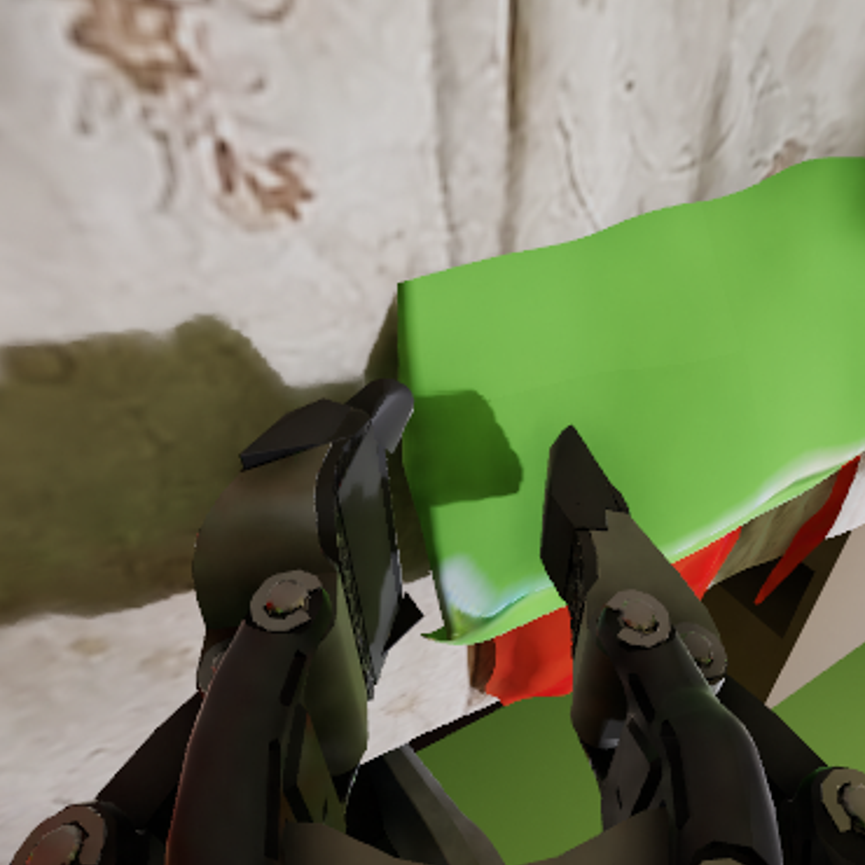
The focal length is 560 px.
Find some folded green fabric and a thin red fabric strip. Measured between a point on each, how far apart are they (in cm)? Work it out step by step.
Folded green fabric: pixel (732, 368), depth ≈ 15.0 cm
Thin red fabric strip: pixel (835, 501), depth ≈ 31.1 cm
Offset in the image plane ≈ 14.4 cm
Depth offset = 31.1 − 15.0 = 16.1 cm
Total distance = √(offset in the image plane² + depth offset²) = √(14.4² + 16.1²) = 21.6 cm
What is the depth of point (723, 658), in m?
0.080
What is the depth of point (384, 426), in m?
0.095
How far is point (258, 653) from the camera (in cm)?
6.3
